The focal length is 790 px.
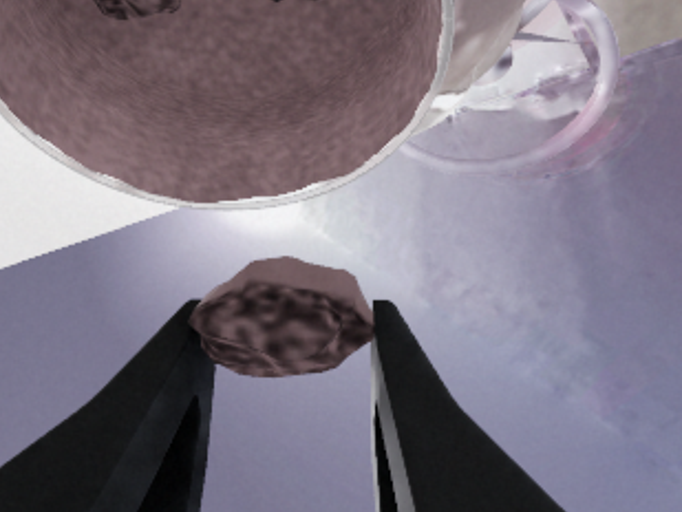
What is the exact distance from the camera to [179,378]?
0.338 ft

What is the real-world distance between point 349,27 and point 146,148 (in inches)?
2.38

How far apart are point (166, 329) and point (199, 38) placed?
114mm

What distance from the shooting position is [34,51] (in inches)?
7.29

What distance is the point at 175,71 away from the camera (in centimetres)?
21.0

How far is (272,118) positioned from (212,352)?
0.111m

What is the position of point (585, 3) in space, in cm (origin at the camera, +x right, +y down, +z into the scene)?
(18.1, -18.8, 57.3)

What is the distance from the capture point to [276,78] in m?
0.212

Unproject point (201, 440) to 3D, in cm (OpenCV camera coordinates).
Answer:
(-2.1, 2.7, 11.8)

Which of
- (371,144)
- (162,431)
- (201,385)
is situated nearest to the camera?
(162,431)

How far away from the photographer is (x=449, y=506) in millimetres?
72

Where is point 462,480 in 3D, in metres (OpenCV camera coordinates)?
(0.012, 0.021, 0.076)

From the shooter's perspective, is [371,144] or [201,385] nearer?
[201,385]

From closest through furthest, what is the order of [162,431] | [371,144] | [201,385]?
[162,431] → [201,385] → [371,144]

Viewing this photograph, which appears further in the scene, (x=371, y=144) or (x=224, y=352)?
(x=371, y=144)

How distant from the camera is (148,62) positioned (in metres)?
0.208

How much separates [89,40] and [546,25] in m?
0.705

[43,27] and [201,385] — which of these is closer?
[201,385]

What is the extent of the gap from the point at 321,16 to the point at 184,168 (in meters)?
0.052

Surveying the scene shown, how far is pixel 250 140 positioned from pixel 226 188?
0.71 inches

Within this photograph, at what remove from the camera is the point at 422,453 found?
81 millimetres

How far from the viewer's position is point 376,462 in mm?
114

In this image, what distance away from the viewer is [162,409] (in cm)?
9.5
